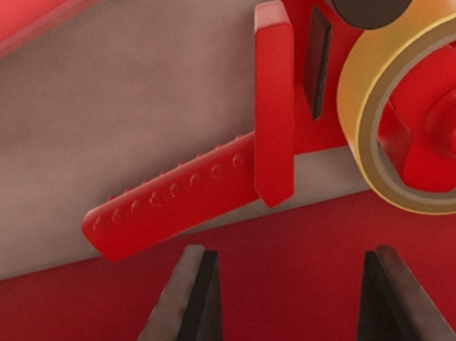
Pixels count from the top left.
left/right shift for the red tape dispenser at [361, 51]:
right by 0.035 m
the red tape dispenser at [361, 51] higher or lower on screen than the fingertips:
higher
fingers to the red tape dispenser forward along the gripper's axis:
0.105 m
